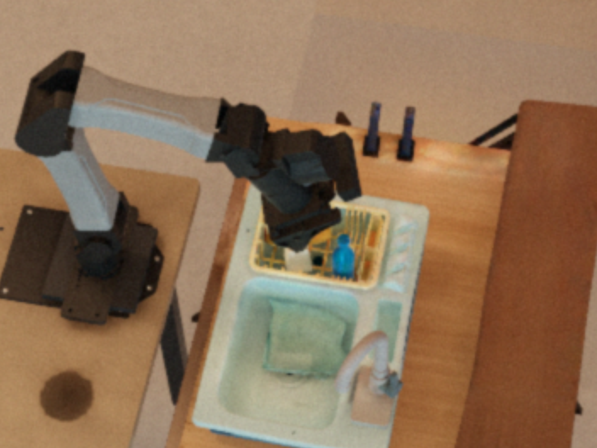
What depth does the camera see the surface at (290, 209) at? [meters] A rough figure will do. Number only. 2.1
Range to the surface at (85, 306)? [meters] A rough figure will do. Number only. 2.3
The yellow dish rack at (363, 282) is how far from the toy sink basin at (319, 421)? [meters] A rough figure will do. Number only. 0.2
